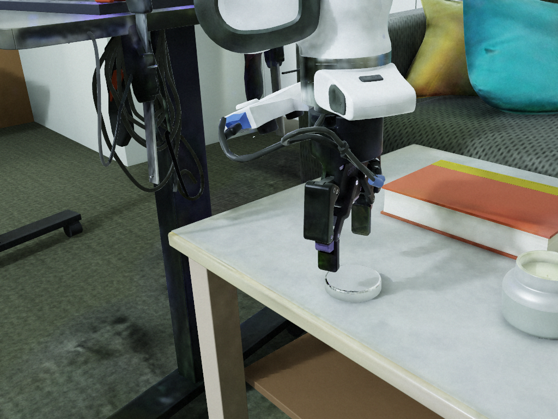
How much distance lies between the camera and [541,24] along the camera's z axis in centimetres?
132.0

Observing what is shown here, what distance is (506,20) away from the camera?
1307 millimetres

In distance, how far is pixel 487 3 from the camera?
4.340 ft

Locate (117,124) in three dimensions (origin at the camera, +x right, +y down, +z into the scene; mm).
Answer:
(-198, -104, 709)

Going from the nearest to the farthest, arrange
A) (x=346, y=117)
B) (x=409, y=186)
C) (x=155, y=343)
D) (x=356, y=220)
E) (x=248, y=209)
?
(x=346, y=117), (x=356, y=220), (x=409, y=186), (x=248, y=209), (x=155, y=343)

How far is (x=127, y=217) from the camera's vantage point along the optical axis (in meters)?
1.994

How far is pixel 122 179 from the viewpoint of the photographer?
2.358m

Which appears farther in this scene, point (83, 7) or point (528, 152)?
point (528, 152)

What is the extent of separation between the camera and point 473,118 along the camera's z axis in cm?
130.7

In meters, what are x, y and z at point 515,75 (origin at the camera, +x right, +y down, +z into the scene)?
(0.520, -0.294, 1.264)

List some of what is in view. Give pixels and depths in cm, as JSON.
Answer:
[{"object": "red book", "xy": [492, 197], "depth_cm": 76.1}, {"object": "silver candle lid", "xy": [350, 289], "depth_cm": 62.4}]

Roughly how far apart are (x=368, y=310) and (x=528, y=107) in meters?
0.879

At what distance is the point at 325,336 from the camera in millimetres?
590

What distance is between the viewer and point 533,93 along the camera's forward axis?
1.266 meters

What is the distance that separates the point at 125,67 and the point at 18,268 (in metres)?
1.168

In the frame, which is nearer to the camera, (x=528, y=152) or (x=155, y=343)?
(x=528, y=152)

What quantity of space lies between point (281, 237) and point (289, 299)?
15.5 centimetres

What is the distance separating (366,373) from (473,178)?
0.345 metres
